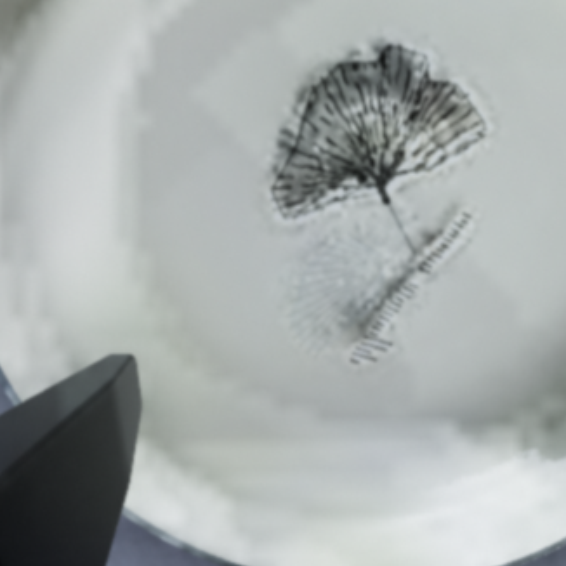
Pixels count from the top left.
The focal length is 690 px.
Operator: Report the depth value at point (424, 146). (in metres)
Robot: About 0.145 m from the camera.
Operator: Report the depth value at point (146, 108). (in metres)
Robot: About 0.143 m from the camera.
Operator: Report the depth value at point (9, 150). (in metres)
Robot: About 0.133 m from the camera.
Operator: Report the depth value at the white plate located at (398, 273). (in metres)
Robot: About 0.149 m from the camera.
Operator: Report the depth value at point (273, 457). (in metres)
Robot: About 0.150 m from the camera.
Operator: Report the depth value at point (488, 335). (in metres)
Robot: About 0.150 m from the camera.
